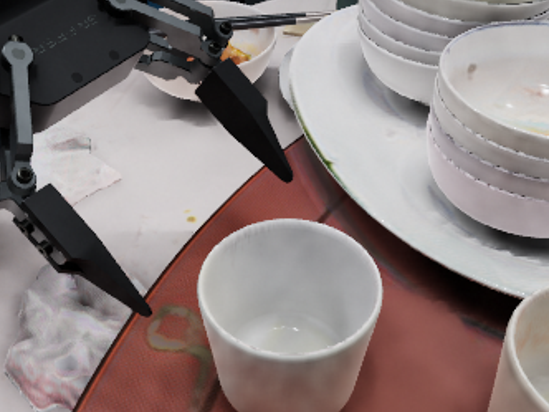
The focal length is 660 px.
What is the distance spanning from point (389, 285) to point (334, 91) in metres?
0.154

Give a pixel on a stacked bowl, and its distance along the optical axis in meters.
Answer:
[536, 76], 0.381 meters

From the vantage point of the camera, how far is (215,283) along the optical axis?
0.279 meters

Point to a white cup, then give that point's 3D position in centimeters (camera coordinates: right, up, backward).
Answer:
(278, 305), at (0.2, -4.8, -31.7)

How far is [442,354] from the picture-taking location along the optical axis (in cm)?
31.9

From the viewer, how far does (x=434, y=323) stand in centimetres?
33.3

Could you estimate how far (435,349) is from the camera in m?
0.321

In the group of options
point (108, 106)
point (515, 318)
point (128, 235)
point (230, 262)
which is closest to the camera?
point (515, 318)

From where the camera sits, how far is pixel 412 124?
1.456ft

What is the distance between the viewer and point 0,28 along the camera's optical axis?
0.241m

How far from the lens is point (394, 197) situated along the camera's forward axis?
365 millimetres

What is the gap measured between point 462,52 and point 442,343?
6.06 inches

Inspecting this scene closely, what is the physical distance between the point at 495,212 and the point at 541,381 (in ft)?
0.268

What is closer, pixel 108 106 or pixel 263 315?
pixel 263 315

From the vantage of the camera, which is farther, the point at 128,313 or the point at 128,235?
the point at 128,235

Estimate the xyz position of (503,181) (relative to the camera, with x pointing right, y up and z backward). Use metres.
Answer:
(0.106, 0.011, -0.314)

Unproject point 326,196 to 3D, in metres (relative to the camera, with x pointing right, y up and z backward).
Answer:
(0.031, 0.006, -0.405)

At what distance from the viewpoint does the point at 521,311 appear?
0.253m

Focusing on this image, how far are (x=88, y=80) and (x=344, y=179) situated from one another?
161 mm
